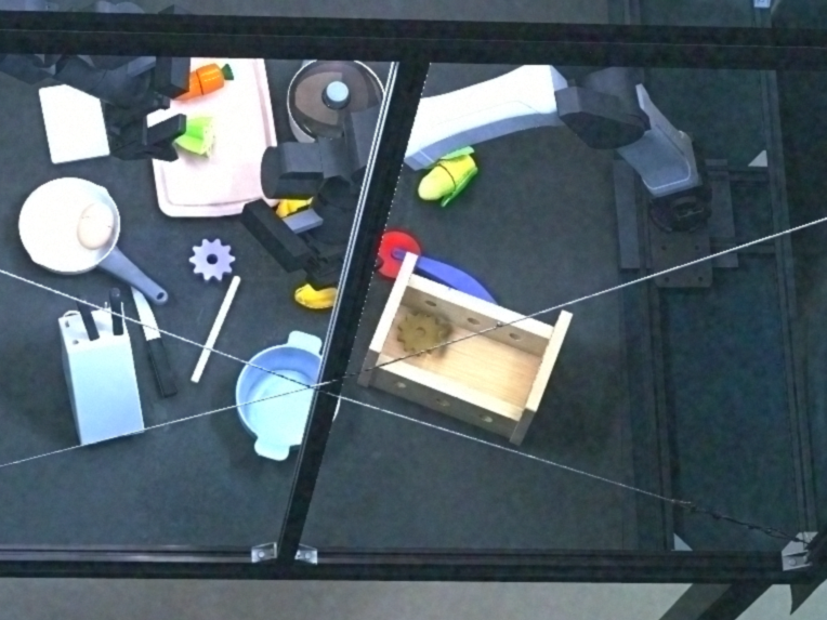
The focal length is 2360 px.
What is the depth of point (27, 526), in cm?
265.5
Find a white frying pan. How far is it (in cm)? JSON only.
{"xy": [50, 222], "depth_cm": 277.8}
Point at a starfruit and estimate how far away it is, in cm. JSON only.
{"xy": [202, 141], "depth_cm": 278.8}
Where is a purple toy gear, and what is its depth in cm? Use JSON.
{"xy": [223, 252], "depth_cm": 277.1}
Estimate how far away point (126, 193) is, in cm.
280.0
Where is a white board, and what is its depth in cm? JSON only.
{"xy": [84, 135], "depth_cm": 281.6}
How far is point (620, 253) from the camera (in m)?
2.79
